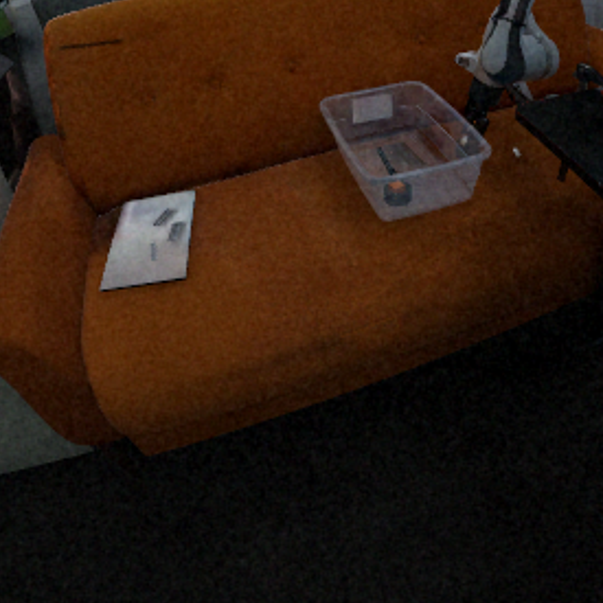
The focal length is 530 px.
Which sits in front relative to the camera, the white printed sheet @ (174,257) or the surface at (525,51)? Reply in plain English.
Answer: The surface at (525,51), it seems.
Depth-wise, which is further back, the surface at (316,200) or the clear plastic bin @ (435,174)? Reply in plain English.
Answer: The surface at (316,200), I'd say.
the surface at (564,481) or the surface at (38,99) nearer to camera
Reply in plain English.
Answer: the surface at (564,481)
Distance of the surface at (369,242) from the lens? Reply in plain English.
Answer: Approximately 1.040 m.
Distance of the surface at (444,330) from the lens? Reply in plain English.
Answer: Roughly 1.023 m.
